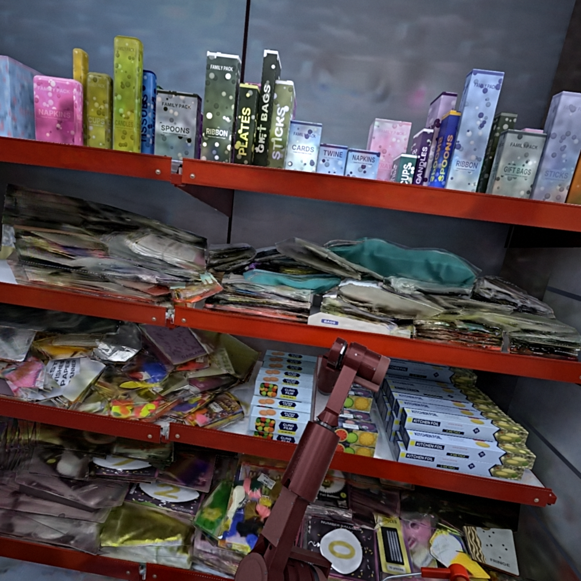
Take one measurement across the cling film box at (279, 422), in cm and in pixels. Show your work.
True size ≈ 6.0 cm
Endpoints: (278, 433), (281, 409)
Size in the image = √((281 - 278)² + (433 - 409)²) = 24 px
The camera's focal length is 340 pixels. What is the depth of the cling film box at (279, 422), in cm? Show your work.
Depth = focal length × true size / size in the image = 340 × 6.0 / 24 = 85.0 cm
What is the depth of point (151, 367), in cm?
103.9
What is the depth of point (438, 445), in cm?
85.0
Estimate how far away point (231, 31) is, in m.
1.111
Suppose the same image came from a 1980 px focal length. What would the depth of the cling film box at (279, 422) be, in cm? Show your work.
Depth = focal length × true size / size in the image = 1980 × 6.0 / 24 = 495.0 cm
